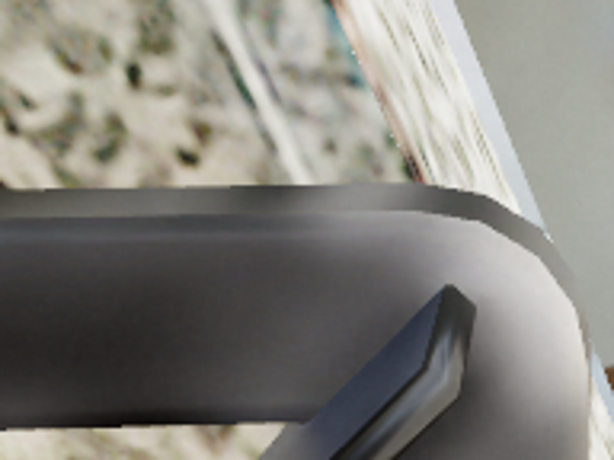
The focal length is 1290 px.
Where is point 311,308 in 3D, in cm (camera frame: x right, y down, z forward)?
(0.1, 0.6, 10.5)

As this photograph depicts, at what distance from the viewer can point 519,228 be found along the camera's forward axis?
0.348 ft

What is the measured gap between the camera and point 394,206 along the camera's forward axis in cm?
10.4

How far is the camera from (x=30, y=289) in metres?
0.108

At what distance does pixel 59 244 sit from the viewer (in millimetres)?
107

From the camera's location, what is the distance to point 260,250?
0.344 feet

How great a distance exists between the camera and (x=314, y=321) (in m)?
0.106

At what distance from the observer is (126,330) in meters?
0.108

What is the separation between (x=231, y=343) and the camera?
0.351 ft
